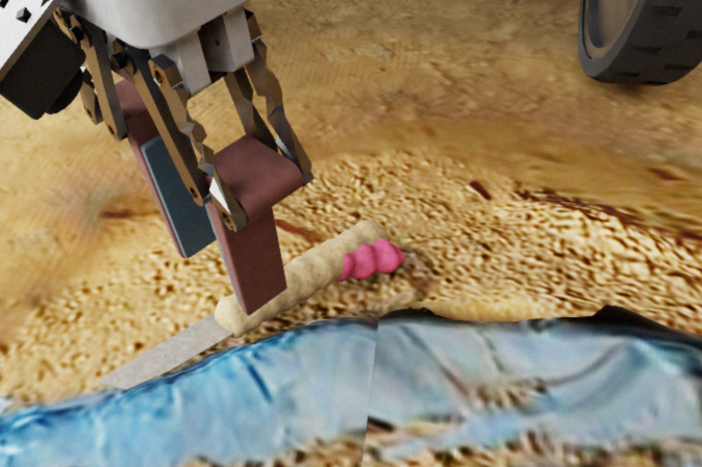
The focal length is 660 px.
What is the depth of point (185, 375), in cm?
28.7
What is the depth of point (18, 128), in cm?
42.0
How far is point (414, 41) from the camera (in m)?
0.487
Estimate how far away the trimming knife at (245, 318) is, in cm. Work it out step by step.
Actual span ≈ 14.7 cm
Endpoints: (121, 388), (389, 239)
Apparent span = √((389 − 121)² + (388 − 239)²) = 307 px
Depth = focal length × actual span / apparent span = 660 × 14.7 / 307 = 31.6 cm
